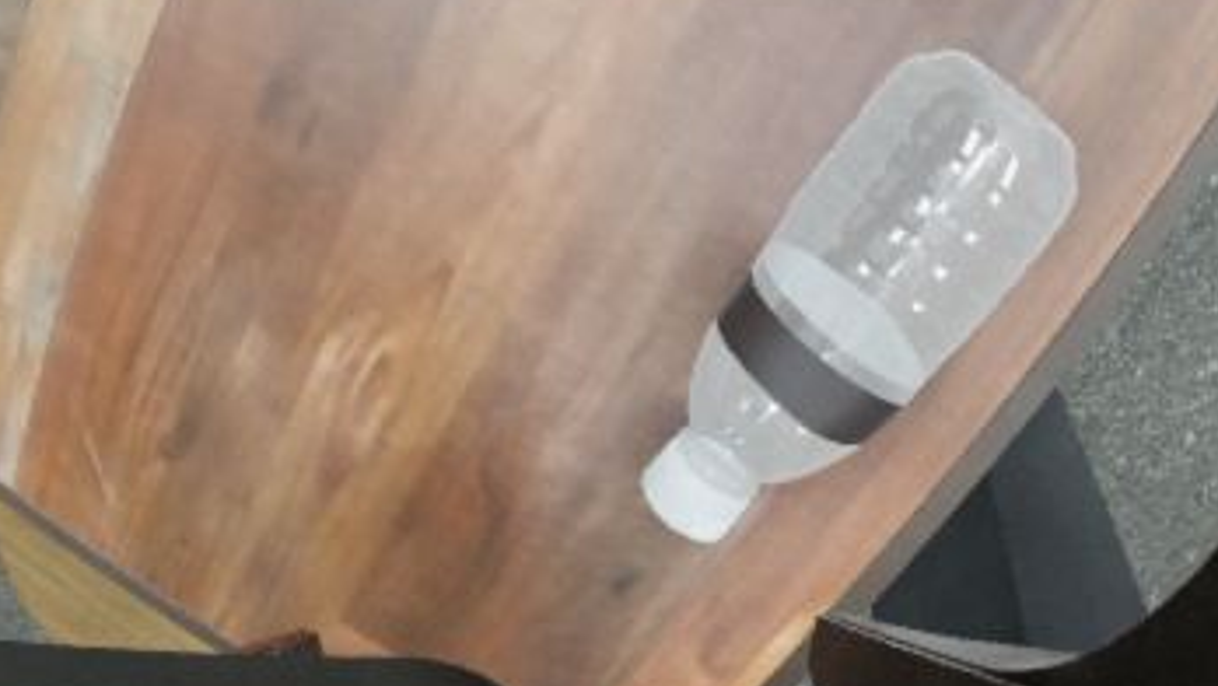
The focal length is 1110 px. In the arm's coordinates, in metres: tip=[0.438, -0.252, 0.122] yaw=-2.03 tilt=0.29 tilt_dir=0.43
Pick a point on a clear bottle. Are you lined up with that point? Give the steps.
Clear bottle: at (803, 344)
Going straight down, the gripper lands at: (701, 229)
Error right in the image ≈ 0.033 m
Error up in the image ≈ -0.015 m
Image right, in the arm's axes = (cos(yaw), sin(yaw)) = (cos(-2.03), sin(-2.03)) = (-0.443, -0.896)
Image up, in the arm's axes = (-sin(yaw), cos(yaw)) = (0.896, -0.443)
Move = error right × image right + error up × image up = 0.033 × (-0.443, -0.896) + (-0.015) × (0.896, -0.443) = (-0.028, -0.023) m
Target = tip + move = (0.438, -0.252) + (-0.028, -0.023) = (0.410, -0.275) m
Distance to move = √((-0.028)² + (-0.023)²) = 0.036 m
Lined up (within 0.02 m)? 0.036 ≥ 0.02, so no
